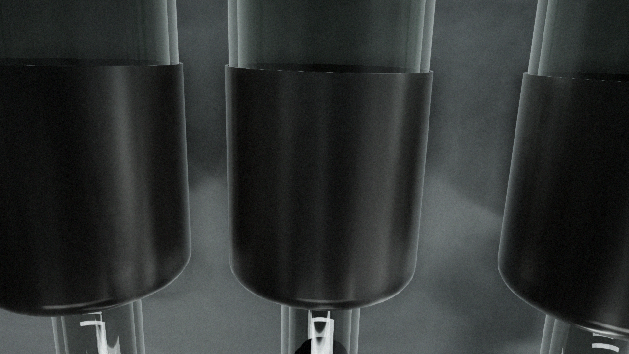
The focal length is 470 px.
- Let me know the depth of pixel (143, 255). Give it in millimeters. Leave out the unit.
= 114
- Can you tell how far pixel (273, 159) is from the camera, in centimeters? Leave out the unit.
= 10.6
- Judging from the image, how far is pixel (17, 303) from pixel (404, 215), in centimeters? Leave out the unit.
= 9.1
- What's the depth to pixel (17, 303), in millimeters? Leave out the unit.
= 107
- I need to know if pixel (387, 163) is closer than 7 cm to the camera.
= no
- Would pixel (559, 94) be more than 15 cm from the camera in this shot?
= no
